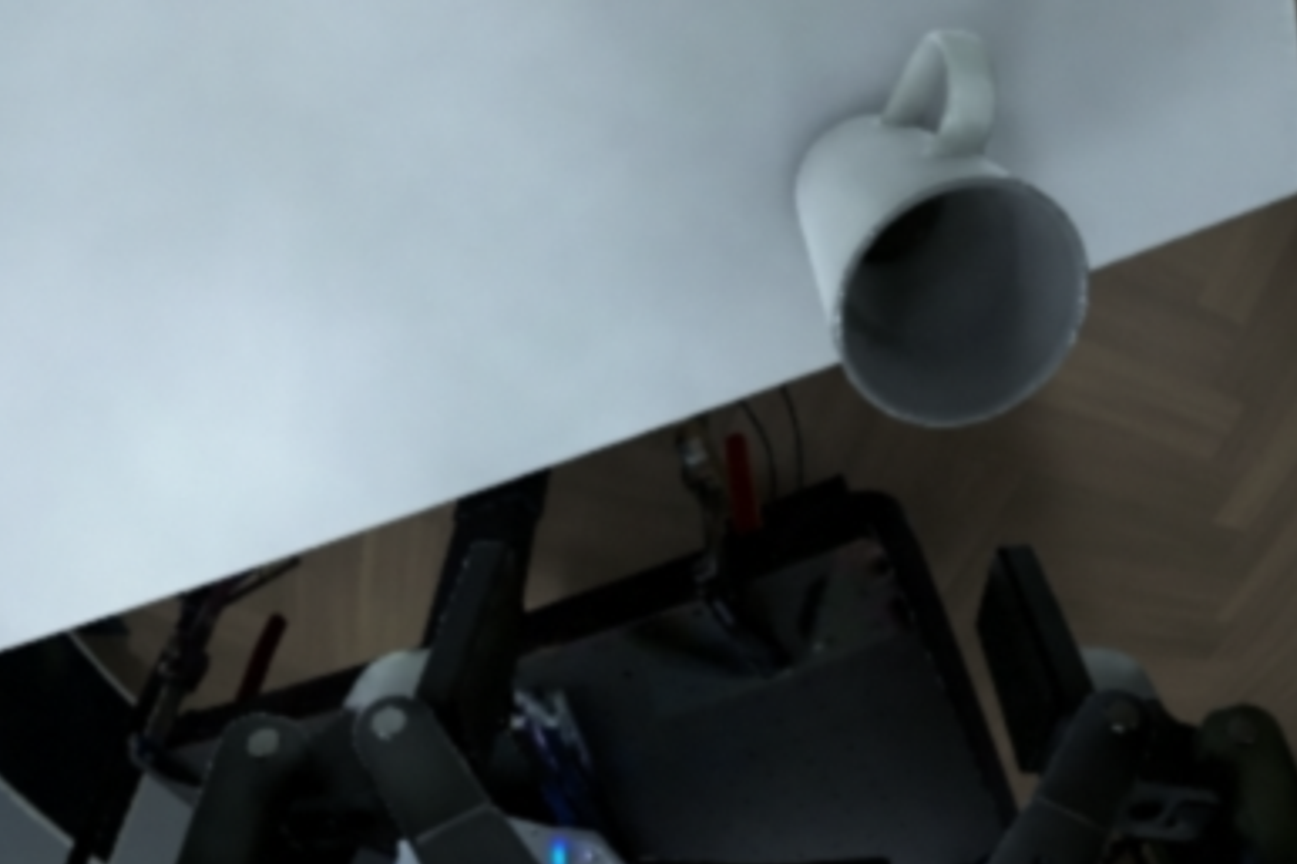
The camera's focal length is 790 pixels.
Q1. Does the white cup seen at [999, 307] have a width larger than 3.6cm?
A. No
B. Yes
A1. B

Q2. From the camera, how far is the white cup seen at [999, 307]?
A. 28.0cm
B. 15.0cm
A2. A

